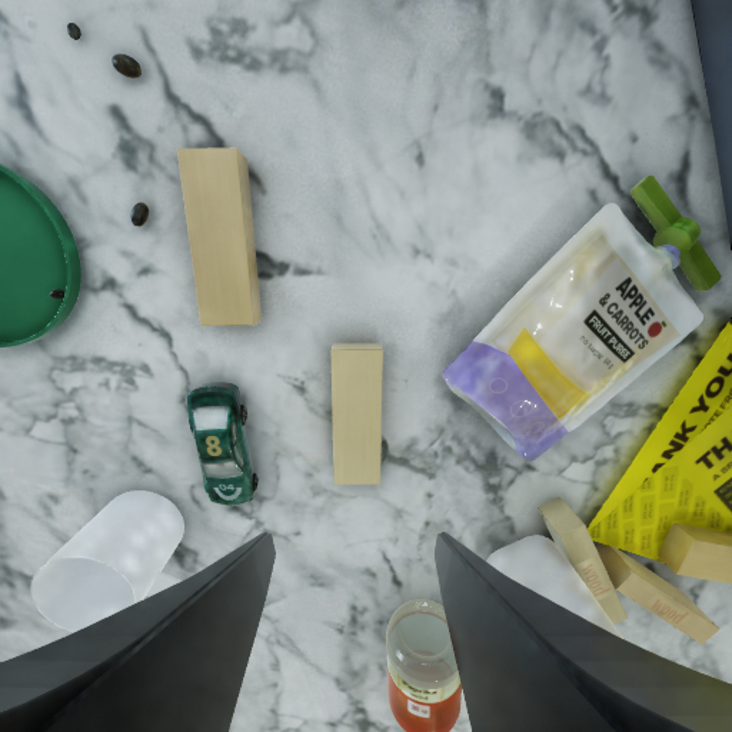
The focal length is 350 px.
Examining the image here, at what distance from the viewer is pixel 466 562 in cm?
8.3

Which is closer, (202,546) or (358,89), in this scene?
(358,89)

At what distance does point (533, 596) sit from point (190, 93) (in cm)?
21.4

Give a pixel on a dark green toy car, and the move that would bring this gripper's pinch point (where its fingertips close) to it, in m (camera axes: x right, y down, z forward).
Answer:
(229, 488), offset (-0.071, 0.010, 0.080)

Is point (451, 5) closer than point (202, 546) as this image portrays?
Yes

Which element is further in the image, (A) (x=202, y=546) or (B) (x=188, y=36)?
(A) (x=202, y=546)

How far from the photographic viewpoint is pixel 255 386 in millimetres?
190

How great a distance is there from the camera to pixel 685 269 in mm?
172

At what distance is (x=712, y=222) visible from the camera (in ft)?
0.571

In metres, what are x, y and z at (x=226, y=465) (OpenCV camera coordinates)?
(-0.072, 0.051, 0.182)

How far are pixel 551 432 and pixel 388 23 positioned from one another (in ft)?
0.660

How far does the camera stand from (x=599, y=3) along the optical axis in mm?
150

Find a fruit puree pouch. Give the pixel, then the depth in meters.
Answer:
[591,285], 0.158 meters

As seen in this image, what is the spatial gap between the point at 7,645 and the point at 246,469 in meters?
0.218

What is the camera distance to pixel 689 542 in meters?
0.204

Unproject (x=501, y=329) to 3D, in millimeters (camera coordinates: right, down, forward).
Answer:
(64, -17, 167)

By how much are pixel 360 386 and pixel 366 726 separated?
0.881 ft

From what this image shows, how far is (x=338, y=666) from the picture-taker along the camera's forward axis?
0.244 metres

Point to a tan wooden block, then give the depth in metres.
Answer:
[226, 228], 0.155 metres

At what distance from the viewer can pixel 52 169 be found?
0.529 ft
